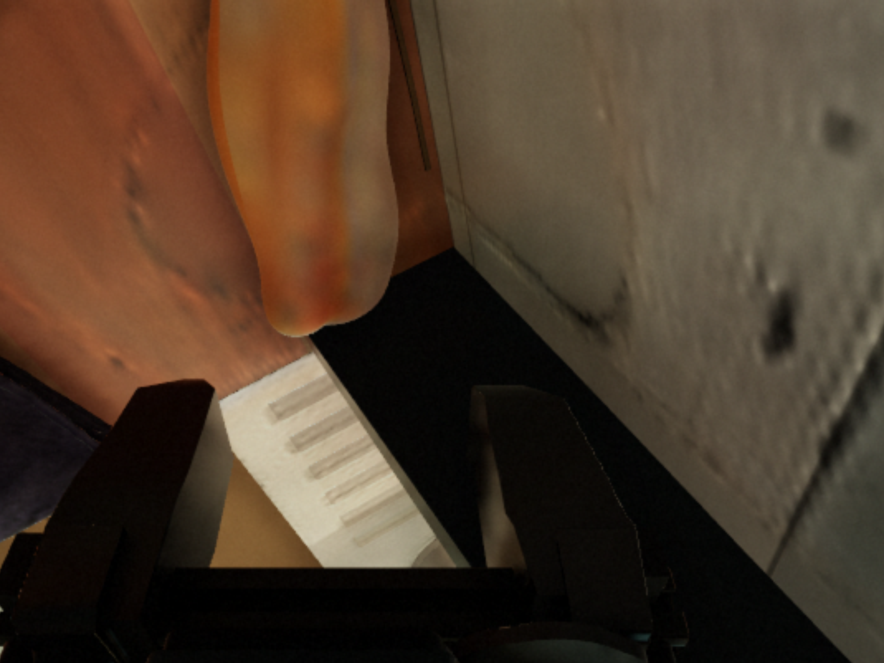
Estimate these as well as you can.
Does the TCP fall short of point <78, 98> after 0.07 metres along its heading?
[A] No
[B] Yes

A

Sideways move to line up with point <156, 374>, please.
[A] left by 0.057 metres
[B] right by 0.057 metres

A

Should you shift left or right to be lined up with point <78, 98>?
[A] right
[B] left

B

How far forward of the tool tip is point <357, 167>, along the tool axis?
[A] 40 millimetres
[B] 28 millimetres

A

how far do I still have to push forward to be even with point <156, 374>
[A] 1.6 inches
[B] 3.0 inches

A

